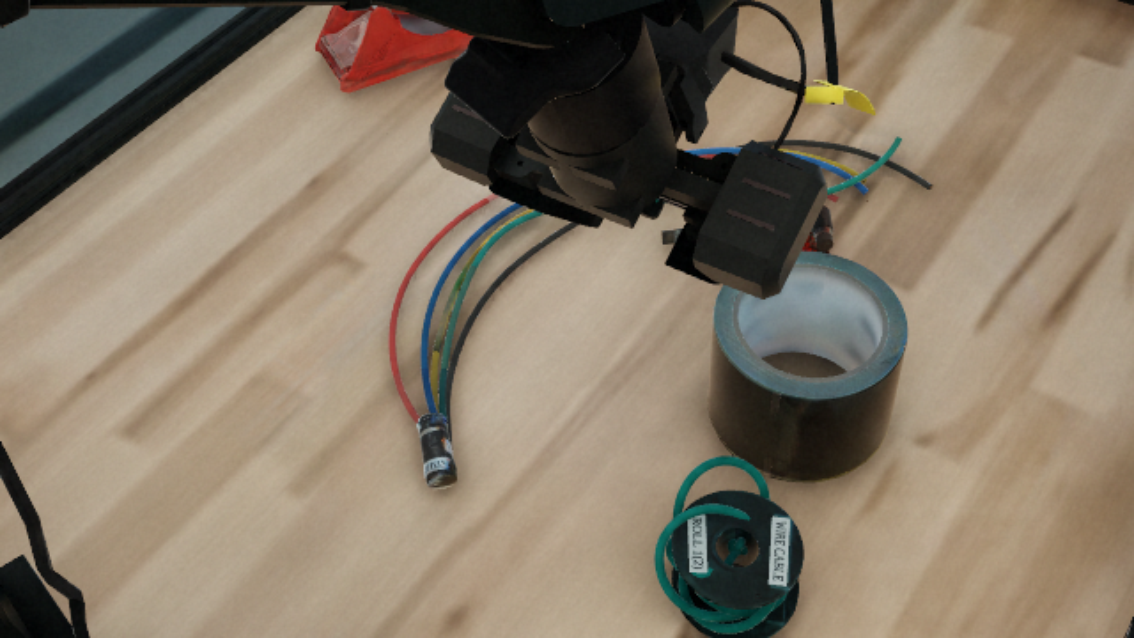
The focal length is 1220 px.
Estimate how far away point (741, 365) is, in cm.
63.6
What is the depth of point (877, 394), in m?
0.636
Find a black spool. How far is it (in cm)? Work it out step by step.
Position in the image: (753, 587)
Opposite edges: (675, 564), (802, 564)
Apparent size = 802 − 675 = 127 px
Real size ≈ 6.2 cm
Depth = focal length × real size ÷ apparent size = 1220 × 6.2 ÷ 127 = 59.6 cm
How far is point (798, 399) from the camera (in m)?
0.623
